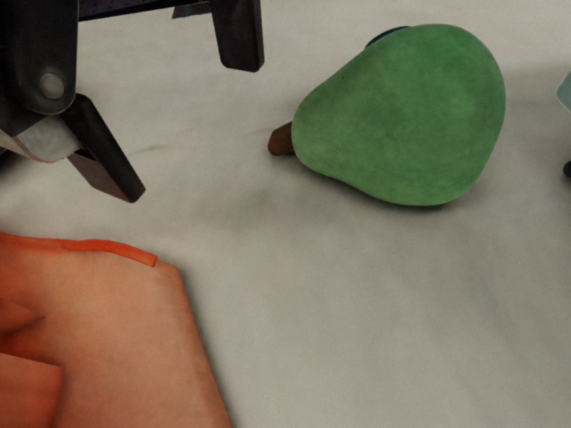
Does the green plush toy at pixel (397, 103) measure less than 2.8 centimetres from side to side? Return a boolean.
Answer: False
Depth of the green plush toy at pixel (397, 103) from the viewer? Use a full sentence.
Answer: The green plush toy at pixel (397, 103) sits 9.9 centimetres from the camera.
